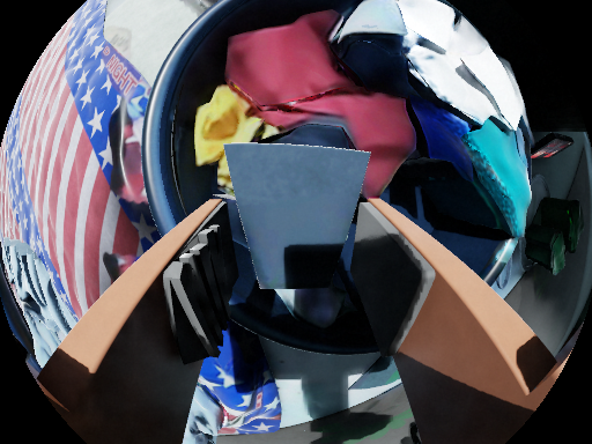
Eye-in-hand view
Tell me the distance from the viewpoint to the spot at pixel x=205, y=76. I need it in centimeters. ~9.8cm
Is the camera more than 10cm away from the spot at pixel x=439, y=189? Yes
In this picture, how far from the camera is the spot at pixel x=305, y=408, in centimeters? ~22.0cm
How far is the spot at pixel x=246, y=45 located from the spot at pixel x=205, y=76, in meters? ~0.031m
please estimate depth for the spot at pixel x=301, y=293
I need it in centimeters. ~11.0cm
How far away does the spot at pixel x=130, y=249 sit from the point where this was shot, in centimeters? ~17.1cm
